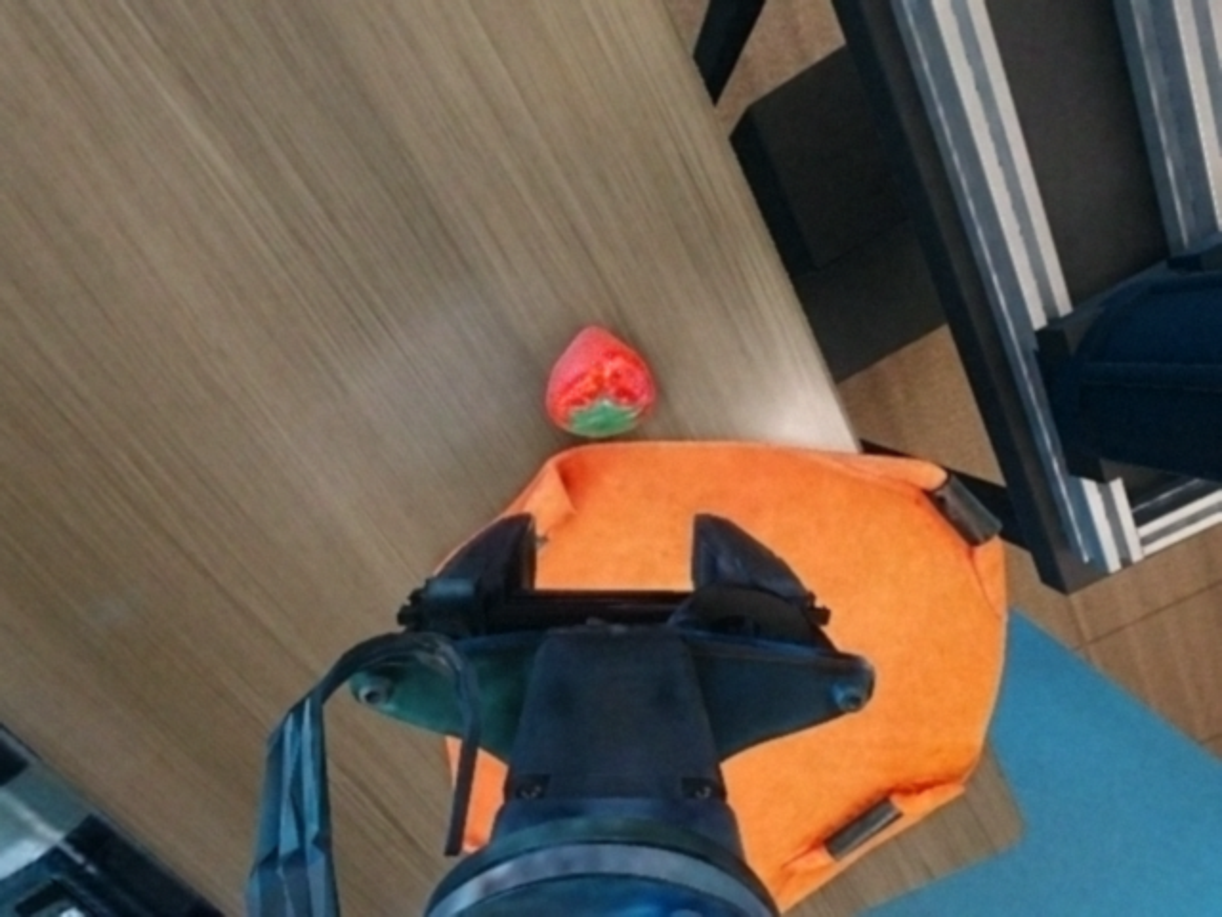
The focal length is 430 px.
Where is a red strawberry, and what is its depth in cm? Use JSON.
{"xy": [596, 379], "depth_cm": 15.1}
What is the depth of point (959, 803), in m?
0.26
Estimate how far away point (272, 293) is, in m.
0.18
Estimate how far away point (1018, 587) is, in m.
1.09
